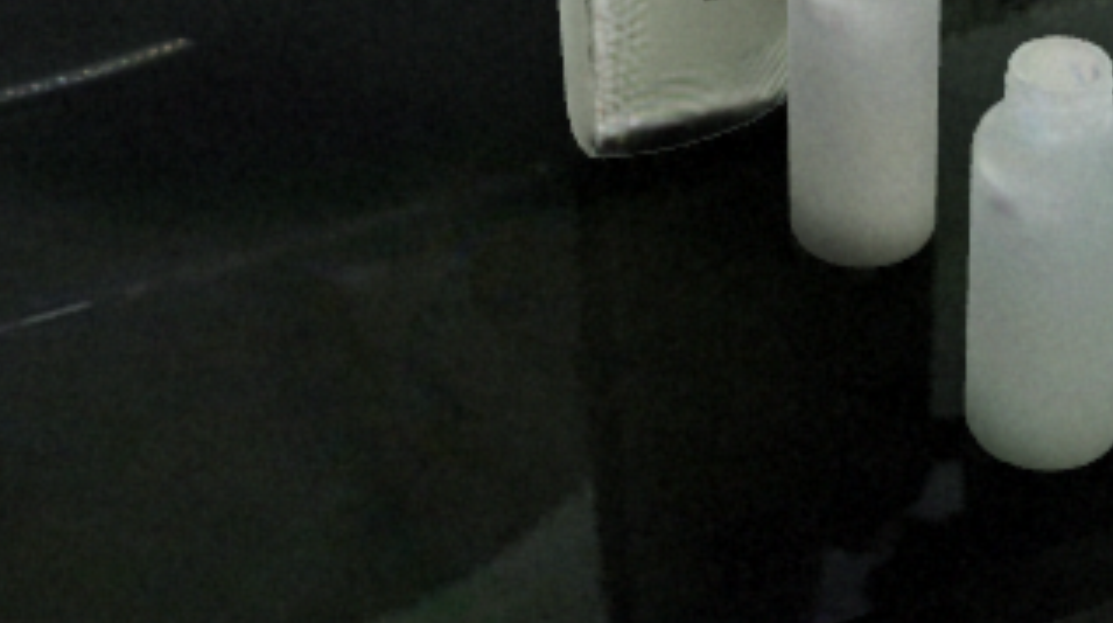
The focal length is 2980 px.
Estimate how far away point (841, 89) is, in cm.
62.9
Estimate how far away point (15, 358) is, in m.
0.637
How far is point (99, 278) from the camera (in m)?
0.661
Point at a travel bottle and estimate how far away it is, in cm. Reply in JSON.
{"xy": [887, 50], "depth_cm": 62.3}
